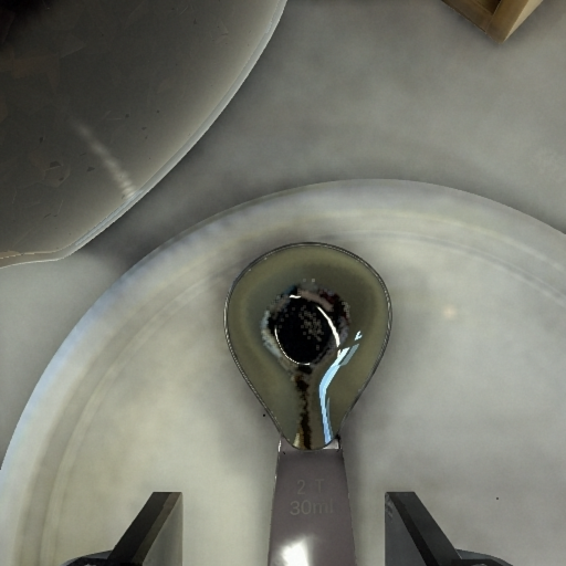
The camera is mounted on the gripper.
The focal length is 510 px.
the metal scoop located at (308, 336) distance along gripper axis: 34 mm
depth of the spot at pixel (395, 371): 168 mm
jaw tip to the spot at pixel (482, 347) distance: 87 mm
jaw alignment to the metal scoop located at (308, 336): right by 8 mm / up by 46 mm
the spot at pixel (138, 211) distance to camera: 183 mm
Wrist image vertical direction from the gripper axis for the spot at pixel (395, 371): up
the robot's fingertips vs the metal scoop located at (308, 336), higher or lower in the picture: lower
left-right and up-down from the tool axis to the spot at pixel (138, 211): left by 53 mm / up by 90 mm
